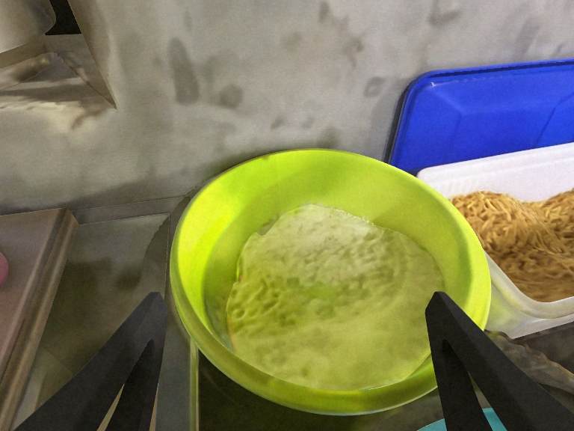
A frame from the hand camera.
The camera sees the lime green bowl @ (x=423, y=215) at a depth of 33.0 centimeters.
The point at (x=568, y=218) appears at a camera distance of 41.4 centimeters.
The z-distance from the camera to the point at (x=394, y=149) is 37.6 centimeters.
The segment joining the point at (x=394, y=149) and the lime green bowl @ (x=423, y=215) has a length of 8.7 centimeters.
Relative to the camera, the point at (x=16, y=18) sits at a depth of 29.1 centimeters.
